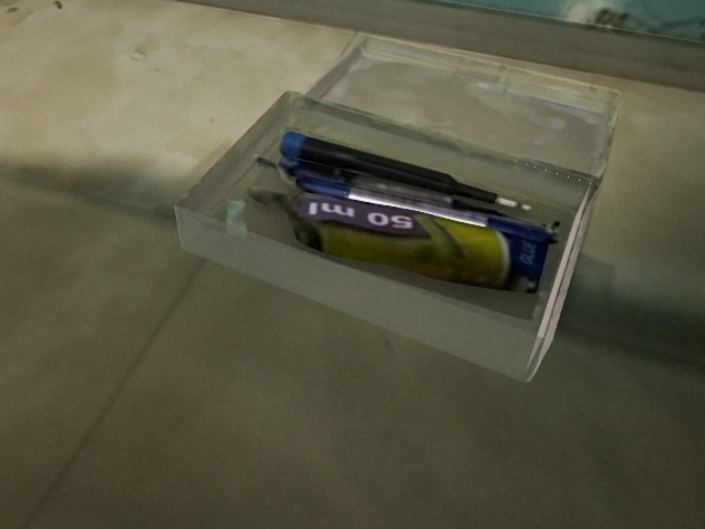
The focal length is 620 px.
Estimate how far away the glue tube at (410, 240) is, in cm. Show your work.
True size ≈ 12.5 cm
Edge pixels: (281, 211), (543, 271)
Size in the image = sqrt((543 - 281)^2 + (271 - 211)^2) = 269 px
Depth = focal length * true size / size in the image = 620 * 12.5 / 269 = 28.8 cm
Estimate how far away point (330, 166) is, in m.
0.326
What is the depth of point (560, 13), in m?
0.399
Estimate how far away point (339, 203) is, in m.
0.302
